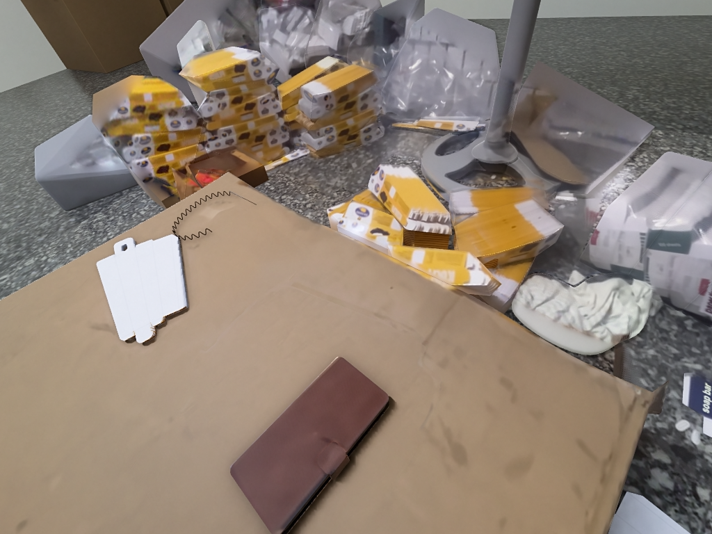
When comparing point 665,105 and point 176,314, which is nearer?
point 176,314

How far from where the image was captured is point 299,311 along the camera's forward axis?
484 millimetres

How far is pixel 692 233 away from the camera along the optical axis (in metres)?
0.521

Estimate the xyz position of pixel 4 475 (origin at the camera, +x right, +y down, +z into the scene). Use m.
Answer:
(-0.402, 0.239, 0.371)

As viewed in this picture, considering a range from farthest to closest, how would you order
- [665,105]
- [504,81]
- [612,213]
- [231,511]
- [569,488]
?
[665,105] → [504,81] → [612,213] → [231,511] → [569,488]

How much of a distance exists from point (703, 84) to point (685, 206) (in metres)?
0.982

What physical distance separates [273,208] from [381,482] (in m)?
0.508

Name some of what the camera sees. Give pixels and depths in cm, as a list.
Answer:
- brown phone case (304, 455): 33.5 cm
- white cloth rag (560, 307): 59.2 cm

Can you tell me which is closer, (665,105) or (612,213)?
(612,213)

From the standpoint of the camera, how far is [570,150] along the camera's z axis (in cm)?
86.8

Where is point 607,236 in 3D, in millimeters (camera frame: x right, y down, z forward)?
(477, -59, 615)

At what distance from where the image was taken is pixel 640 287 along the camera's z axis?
605mm

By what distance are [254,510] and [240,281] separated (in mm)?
319

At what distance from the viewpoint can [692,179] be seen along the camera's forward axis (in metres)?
0.609

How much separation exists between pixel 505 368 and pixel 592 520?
14.8 cm

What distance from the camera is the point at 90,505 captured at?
1.124 ft

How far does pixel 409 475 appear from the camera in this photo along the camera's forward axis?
1.075ft

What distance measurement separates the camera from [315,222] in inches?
24.10
